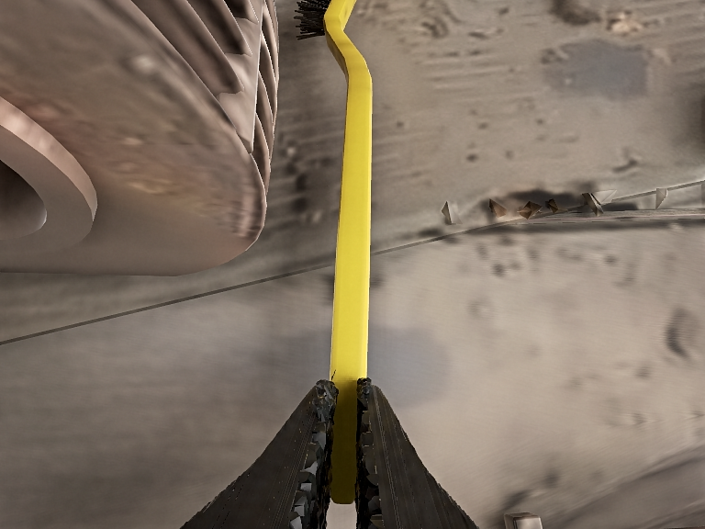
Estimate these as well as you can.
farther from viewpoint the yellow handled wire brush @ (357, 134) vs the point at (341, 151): The point at (341, 151).
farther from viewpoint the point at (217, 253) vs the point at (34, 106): The point at (217, 253).
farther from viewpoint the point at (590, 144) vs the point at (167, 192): The point at (590, 144).
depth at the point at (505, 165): 15 cm.
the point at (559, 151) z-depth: 15 cm.
